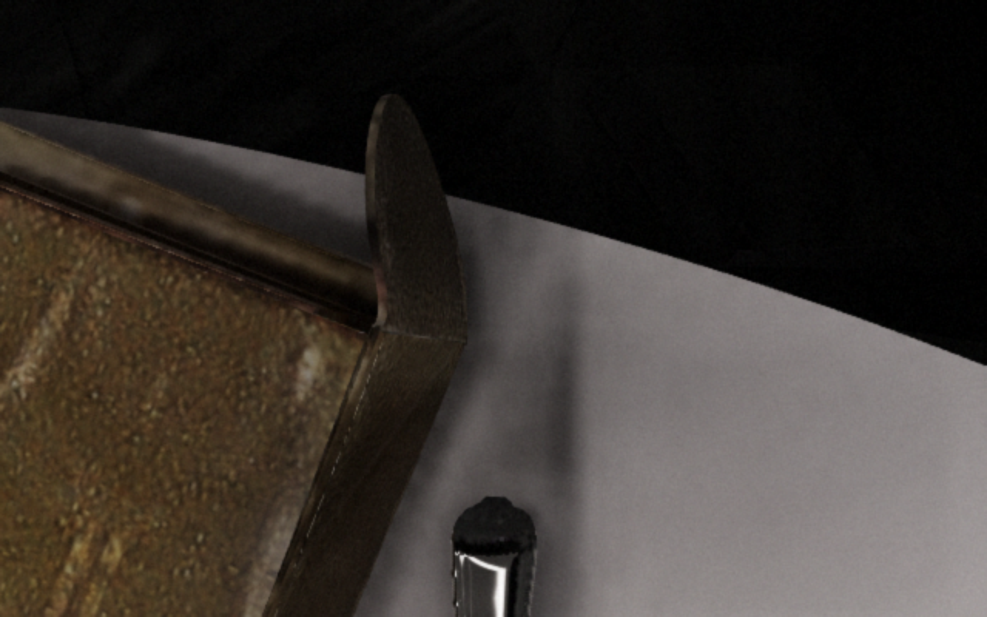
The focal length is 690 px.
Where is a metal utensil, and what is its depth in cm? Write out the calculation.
Location: (480, 582)
Endpoints: (450, 556), (536, 556)
Apparent span = 536 - 450 = 86 px
True span ≈ 2.0 cm
Distance = focal length · true span / apparent span = 690 · 2.0 / 86 = 16.0 cm
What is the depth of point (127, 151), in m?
0.16
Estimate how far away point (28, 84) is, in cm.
90.2
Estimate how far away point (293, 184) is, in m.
0.16
